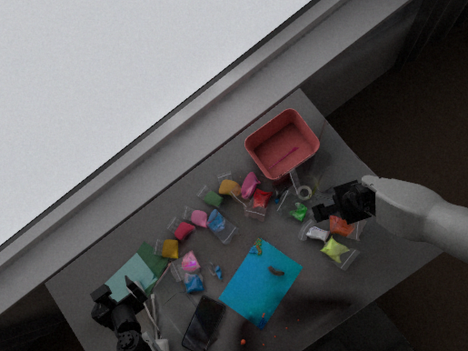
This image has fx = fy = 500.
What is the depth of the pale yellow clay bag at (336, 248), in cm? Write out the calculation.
Real span ≈ 8.4 cm
Opposite edges: (327, 241), (352, 261)
Span in the image = √((352 − 327)² + (261 − 241)²) = 32 px
Distance from the camera = focal length × real span ÷ span in the image = 500 × 8.4 ÷ 32 = 131.2 cm
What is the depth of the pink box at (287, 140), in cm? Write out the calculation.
Real span ≈ 17.0 cm
Opposite edges: (256, 163), (307, 126)
Span in the image = √((307 − 256)² + (163 − 126)²) = 63 px
Distance from the camera = focal length × real span ÷ span in the image = 500 × 17.0 ÷ 63 = 134.9 cm
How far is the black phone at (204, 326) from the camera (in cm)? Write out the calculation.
Real span ≈ 7.9 cm
Opposite edges: (190, 320), (216, 331)
Span in the image = √((216 − 190)² + (331 − 320)²) = 28 px
Distance from the camera = focal length × real span ÷ span in the image = 500 × 7.9 ÷ 28 = 141.1 cm
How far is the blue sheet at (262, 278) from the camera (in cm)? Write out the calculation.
Real span ≈ 21.4 cm
Opposite edges: (239, 314), (281, 251)
Span in the image = √((281 − 239)² + (314 − 251)²) = 76 px
Distance from the camera = focal length × real span ÷ span in the image = 500 × 21.4 ÷ 76 = 140.8 cm
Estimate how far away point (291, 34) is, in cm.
146.6
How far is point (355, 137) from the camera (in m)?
2.15
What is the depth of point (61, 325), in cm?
234.8
